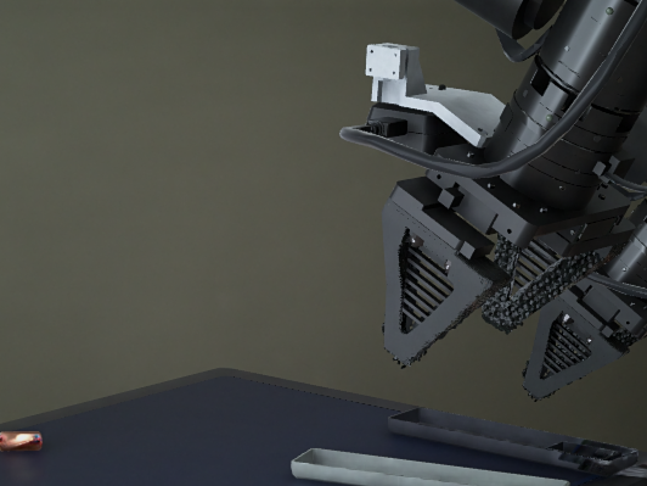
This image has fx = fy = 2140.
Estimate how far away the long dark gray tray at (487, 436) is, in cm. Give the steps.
Actual size ~ 20.2 cm
Edge pixels: (389, 417), (633, 465)
Apparent size = sqrt((633 - 389)**2 + (465 - 417)**2) = 249 px
Depth = focal length * actual size / apparent size = 2140 * 20.2 / 249 = 173.6 cm
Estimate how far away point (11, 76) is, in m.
1.82
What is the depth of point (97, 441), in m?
1.66
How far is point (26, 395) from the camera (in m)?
1.89
